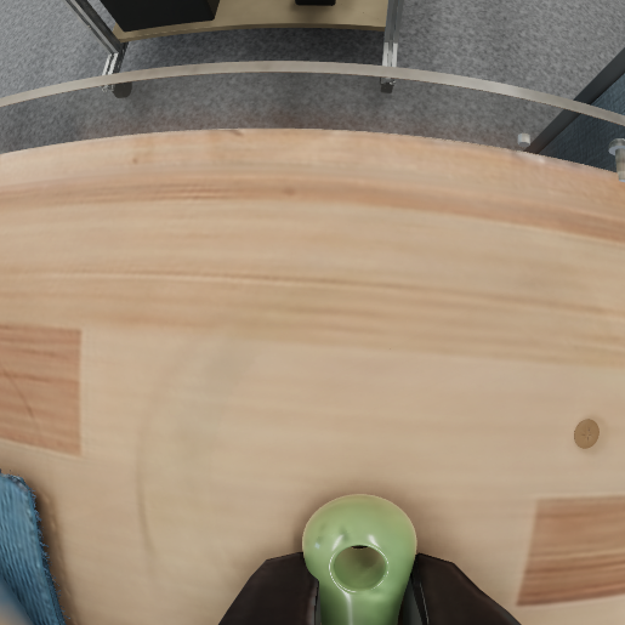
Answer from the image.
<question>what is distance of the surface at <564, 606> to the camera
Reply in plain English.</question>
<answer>Close to 8.3 cm.</answer>
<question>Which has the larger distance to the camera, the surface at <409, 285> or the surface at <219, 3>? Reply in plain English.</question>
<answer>The surface at <219, 3> is more distant.</answer>
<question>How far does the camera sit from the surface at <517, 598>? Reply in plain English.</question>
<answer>8.5 cm from the camera.</answer>
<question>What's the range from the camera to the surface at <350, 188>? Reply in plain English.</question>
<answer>Looks like 9.4 cm.</answer>
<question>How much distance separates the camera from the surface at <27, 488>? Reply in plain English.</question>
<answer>Looks like 9.3 cm.</answer>
